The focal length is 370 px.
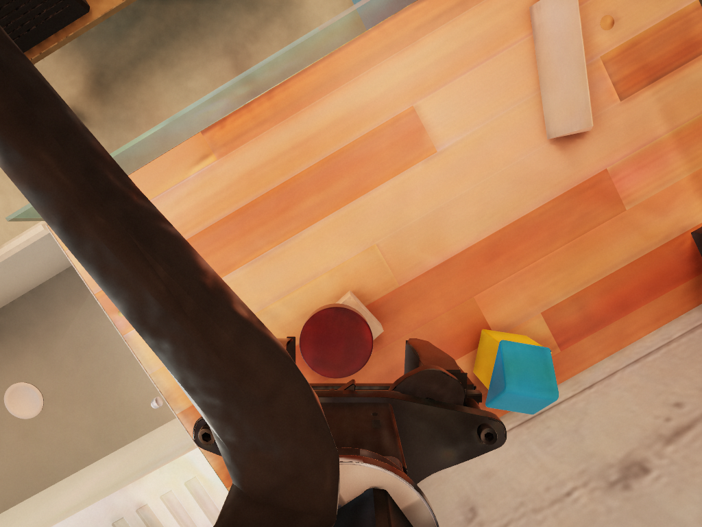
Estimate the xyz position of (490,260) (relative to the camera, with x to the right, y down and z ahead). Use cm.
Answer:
(8.6, -0.2, 22.9)

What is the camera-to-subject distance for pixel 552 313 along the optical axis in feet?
0.77

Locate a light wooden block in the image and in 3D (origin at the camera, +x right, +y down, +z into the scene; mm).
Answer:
[565, 104], at (120, -89, 207)

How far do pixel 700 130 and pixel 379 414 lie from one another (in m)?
0.26

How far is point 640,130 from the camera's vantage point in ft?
0.73

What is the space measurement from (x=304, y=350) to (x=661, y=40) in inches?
10.72

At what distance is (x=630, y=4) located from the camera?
0.698 ft

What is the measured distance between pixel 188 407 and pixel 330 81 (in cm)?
21.8

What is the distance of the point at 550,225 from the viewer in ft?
0.74

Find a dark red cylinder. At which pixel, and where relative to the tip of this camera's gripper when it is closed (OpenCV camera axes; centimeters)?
(339, 348), offset (-0.6, -0.3, 1.3)

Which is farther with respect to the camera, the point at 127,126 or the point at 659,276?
the point at 127,126

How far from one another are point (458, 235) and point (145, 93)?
74.9 cm

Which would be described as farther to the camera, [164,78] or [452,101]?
[164,78]

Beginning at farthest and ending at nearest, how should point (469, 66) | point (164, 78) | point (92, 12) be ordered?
1. point (164, 78)
2. point (92, 12)
3. point (469, 66)

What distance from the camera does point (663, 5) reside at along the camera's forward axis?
0.700 feet

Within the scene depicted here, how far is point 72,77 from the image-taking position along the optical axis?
2.343ft

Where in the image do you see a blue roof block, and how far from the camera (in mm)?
[524,383], 190 mm

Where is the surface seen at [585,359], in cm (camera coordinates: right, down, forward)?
(15.1, 6.2, 23.8)

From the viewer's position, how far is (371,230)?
225 mm

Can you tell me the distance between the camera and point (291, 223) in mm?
223
